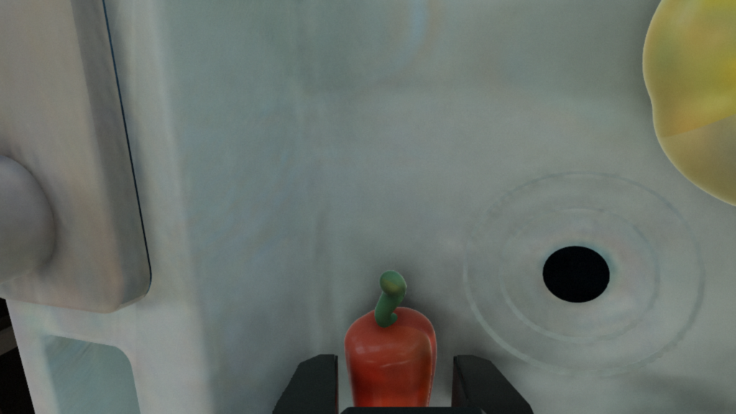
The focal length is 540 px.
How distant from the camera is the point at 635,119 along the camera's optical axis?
5.40 inches

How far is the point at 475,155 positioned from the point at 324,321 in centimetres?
7.7

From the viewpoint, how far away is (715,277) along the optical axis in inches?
5.52

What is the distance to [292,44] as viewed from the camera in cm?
15.9

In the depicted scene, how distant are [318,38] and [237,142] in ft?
0.148

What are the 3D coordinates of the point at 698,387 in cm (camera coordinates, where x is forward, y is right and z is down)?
(14.9, 9.0, 4.9)

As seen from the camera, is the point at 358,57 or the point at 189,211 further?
the point at 358,57

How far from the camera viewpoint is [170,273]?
0.426 feet

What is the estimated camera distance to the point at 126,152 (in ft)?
0.404

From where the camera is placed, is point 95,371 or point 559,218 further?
point 95,371

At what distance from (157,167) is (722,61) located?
0.108 meters

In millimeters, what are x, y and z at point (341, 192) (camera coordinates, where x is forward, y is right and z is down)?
(173, -9, -5)

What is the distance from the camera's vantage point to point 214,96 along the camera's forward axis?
130mm

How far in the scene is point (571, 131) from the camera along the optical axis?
0.143 metres

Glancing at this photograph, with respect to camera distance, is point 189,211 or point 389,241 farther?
point 389,241

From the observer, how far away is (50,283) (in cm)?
13.4

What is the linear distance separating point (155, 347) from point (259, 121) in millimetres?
65
